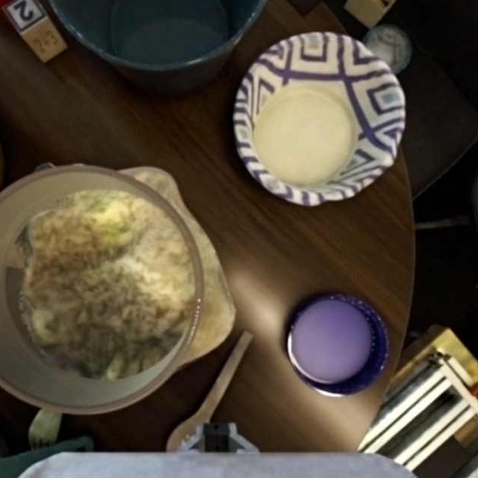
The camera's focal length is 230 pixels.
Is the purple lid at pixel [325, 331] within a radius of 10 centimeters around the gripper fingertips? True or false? false
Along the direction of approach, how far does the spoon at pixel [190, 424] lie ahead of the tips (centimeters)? approx. 5.1 centimeters
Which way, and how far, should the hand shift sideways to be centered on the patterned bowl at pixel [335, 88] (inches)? right: 4.7 inches
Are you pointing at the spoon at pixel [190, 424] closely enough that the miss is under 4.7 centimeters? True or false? true
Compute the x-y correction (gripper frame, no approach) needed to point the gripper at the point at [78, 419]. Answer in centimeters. left: 13.7 centimeters / down: 2.0 centimeters
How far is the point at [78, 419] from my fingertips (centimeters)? approx. 14.9 centimeters
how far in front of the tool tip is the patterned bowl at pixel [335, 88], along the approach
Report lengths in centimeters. approx. 0.8 centimeters
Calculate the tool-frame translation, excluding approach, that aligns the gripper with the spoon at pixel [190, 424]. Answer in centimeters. left: 2.4 centimeters / down: 2.2 centimeters
